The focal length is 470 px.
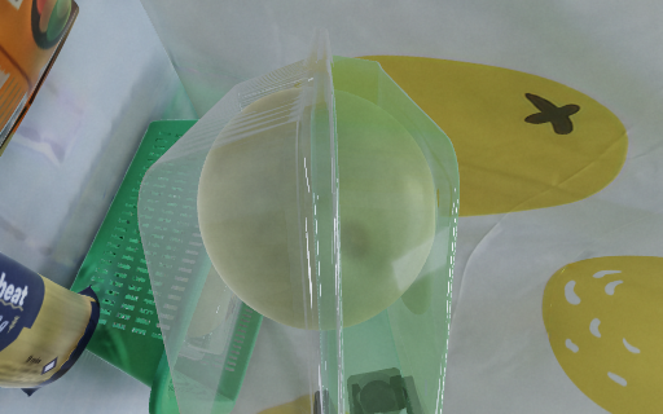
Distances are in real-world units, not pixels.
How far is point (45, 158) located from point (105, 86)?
7.5 centimetres

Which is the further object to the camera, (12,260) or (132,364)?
(132,364)

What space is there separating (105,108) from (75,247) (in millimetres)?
109

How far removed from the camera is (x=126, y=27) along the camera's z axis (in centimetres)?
35.3

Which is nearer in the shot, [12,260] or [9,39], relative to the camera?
[9,39]

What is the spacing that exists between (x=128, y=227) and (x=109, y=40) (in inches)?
5.53

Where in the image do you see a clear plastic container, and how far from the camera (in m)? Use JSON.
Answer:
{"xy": [254, 215], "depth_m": 0.091}

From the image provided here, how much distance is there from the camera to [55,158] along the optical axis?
30.9 cm

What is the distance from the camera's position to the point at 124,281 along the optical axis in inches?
13.86

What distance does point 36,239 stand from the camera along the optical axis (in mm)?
311

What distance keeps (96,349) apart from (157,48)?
0.25m

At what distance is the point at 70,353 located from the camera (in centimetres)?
30.7

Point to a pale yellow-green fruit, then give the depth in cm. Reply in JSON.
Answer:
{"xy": [273, 101], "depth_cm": 12.6}

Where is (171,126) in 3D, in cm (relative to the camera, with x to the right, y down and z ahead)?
(-14.1, -7.1, 41.2)

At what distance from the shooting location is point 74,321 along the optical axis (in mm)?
301

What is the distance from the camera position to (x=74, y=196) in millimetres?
340

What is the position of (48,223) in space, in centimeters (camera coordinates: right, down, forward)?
(-19.3, 1.1, 31.9)

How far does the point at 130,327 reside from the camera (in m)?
0.34

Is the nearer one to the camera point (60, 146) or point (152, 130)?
point (60, 146)
